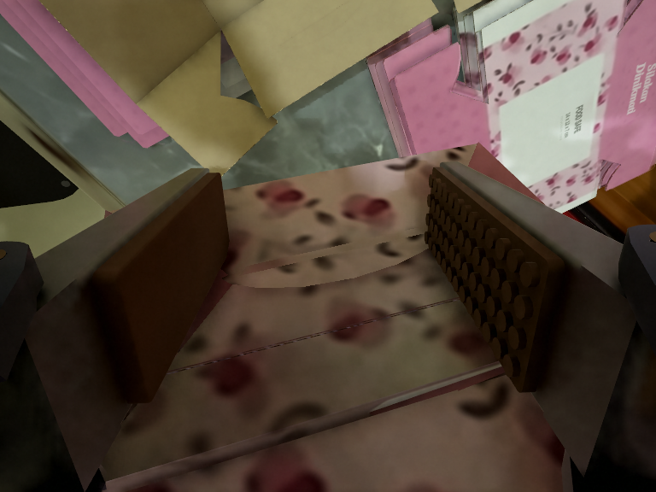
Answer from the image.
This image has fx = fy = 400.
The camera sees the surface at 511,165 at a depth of 39.4 cm.
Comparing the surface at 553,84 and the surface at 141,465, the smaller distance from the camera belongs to the surface at 141,465.
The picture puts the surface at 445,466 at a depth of 6.8 cm.
